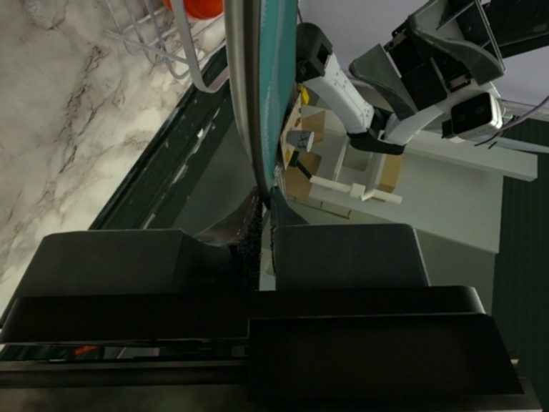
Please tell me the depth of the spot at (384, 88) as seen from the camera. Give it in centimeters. 30.3 cm
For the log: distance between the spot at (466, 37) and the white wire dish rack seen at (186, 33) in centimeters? 27.2 cm
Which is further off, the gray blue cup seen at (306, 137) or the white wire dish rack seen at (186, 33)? The gray blue cup
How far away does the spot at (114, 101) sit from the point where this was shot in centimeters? 27.6 cm
